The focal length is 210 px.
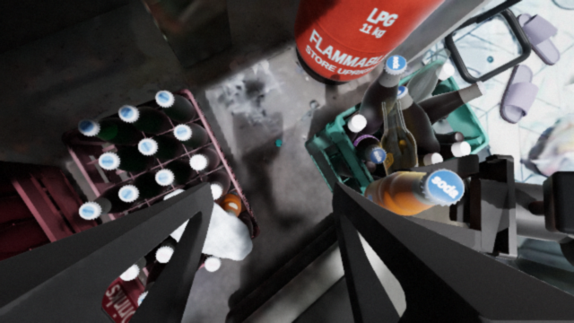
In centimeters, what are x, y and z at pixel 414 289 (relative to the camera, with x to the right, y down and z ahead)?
(2.6, 2.6, 4.2)

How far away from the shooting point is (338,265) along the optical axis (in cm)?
44.9

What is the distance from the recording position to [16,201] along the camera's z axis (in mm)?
400

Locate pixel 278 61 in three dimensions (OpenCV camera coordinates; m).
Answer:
(-0.028, -0.332, 0.681)

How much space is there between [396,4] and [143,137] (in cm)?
58.4

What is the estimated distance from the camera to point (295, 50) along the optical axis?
2.284 feet

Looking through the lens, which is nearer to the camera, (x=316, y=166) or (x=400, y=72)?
(x=400, y=72)

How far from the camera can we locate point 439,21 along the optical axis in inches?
21.17

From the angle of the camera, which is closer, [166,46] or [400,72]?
[400,72]

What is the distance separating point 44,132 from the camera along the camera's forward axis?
54.8 centimetres

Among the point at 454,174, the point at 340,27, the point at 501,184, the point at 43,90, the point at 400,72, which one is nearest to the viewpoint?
the point at 454,174

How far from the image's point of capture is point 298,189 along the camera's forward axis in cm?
64.4

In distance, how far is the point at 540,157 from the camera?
72.4 centimetres

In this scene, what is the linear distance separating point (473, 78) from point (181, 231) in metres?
1.036

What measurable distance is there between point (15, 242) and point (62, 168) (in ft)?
0.794

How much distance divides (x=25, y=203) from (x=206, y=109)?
0.426m

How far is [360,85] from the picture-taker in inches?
28.45
